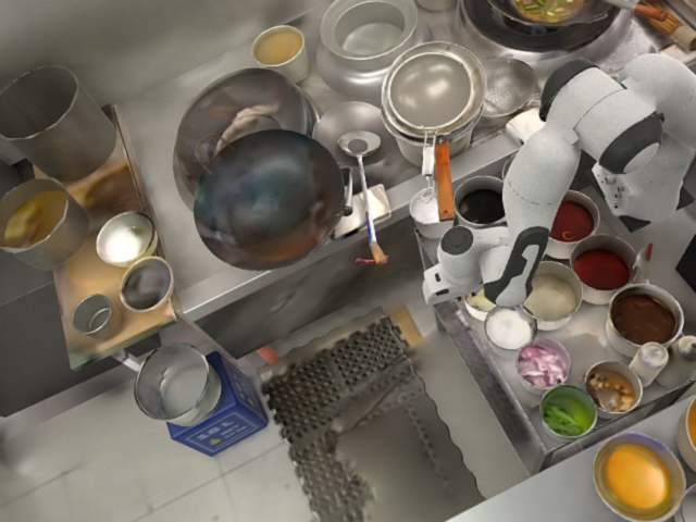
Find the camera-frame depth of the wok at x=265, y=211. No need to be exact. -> 1.8 meters.
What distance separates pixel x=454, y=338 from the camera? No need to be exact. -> 2.1 meters.
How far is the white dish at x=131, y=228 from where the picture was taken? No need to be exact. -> 1.9 meters.
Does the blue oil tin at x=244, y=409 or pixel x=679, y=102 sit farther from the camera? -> The blue oil tin at x=244, y=409.
